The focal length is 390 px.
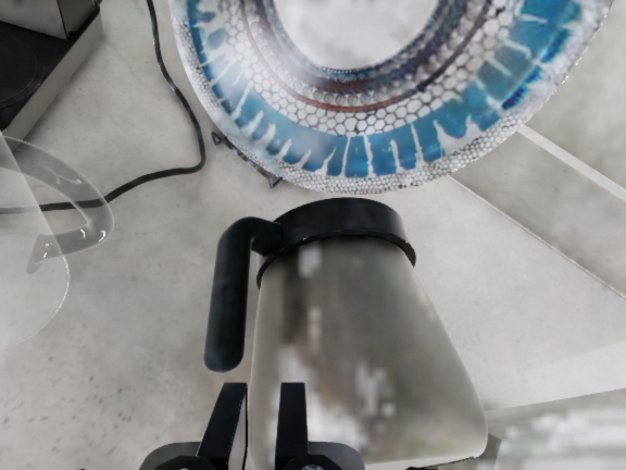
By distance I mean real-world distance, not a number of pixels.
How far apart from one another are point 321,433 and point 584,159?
0.443m

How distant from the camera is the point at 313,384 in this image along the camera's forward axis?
214mm

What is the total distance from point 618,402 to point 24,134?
53.5 centimetres

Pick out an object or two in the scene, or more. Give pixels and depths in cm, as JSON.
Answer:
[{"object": "black power cord", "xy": [175, 172], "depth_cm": 36.7}, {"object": "plate stand", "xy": [250, 163], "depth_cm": 41.8}]

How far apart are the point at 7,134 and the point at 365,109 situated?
353mm

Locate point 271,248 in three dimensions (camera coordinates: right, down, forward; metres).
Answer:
(-0.032, 0.010, 0.291)

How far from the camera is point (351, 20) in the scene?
38.9 cm

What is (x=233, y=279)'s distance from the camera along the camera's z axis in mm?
238

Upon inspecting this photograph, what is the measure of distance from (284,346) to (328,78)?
293 mm

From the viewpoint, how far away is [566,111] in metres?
0.442

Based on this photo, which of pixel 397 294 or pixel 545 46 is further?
pixel 545 46

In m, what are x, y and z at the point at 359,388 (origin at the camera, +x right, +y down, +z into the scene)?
(0.024, 0.081, 0.207)

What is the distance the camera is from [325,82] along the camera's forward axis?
1.361 feet

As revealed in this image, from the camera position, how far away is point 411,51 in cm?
38.1

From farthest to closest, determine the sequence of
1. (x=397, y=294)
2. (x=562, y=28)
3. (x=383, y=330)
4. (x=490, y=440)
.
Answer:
(x=562, y=28), (x=490, y=440), (x=397, y=294), (x=383, y=330)

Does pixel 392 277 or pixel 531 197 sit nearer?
pixel 392 277

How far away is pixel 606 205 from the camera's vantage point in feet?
1.502

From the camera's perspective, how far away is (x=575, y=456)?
24.1 centimetres
